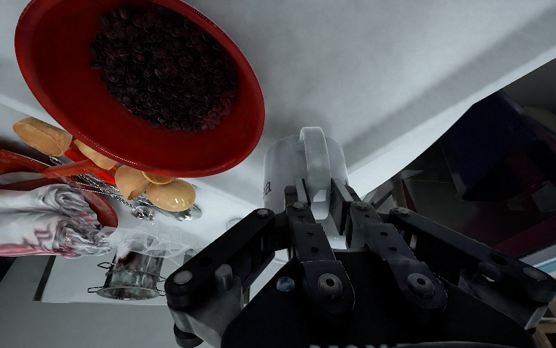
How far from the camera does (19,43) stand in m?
0.147

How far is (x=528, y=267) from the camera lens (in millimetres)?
86

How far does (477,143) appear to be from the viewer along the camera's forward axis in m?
0.981

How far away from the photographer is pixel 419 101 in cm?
24.4

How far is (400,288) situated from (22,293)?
52.07 inches

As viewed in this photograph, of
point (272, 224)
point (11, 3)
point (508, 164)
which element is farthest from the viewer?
point (508, 164)

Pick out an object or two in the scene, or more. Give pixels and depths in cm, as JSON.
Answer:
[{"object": "white striped towel", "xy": [24, 231], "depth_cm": 31.2}, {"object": "metal pot", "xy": [124, 284], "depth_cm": 43.7}, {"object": "dark beans", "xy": [166, 93], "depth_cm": 21.8}, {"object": "red bowl", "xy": [56, 40], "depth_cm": 16.5}]

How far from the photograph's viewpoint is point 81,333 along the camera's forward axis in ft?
2.755

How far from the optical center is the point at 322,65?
0.219 meters

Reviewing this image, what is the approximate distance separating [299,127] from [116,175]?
0.760 ft

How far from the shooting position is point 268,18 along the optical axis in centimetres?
18.9

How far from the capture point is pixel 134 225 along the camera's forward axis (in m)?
0.456

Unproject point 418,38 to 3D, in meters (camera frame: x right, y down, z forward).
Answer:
(0.115, -0.111, 0.202)

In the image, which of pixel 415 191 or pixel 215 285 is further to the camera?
pixel 415 191

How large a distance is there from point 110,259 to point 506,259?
1037mm

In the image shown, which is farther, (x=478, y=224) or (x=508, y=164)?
(x=478, y=224)

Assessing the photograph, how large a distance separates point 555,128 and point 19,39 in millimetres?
1574

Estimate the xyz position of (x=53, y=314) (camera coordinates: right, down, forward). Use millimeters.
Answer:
(-787, 490, 863)
